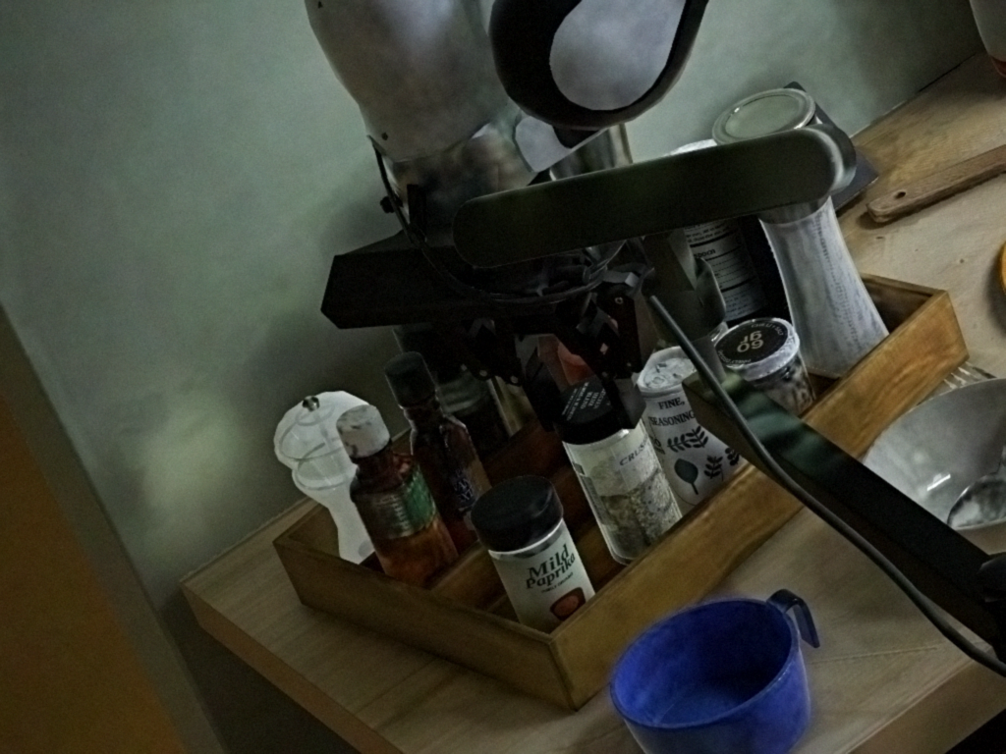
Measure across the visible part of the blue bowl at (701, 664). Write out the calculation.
Physical span: about 11.0 cm
Edge pixels: (613, 671), (805, 671)
Span in pixels = 805 - 613 = 192 px
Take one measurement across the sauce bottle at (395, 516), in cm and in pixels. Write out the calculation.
Physical span: about 4.5 cm
Edge pixels: (365, 530), (434, 500)
Span in pixels = sqrt((434 - 365)^2 + (530 - 500)^2) = 75 px
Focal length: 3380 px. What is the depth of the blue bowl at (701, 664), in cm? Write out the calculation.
Depth = focal length * physical span / span in pixels = 3380 * 11.0 / 192 = 193.6 cm
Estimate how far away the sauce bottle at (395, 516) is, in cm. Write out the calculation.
Depth = focal length * physical span / span in pixels = 3380 * 4.5 / 75 = 202.8 cm
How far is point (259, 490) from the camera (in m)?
2.23
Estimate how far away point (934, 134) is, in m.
2.35
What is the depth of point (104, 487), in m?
2.17
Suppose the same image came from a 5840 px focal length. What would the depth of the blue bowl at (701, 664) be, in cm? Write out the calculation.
Depth = focal length * physical span / span in pixels = 5840 * 11.0 / 192 = 334.6 cm
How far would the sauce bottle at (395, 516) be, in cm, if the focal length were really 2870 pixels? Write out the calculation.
Depth = focal length * physical span / span in pixels = 2870 * 4.5 / 75 = 172.2 cm
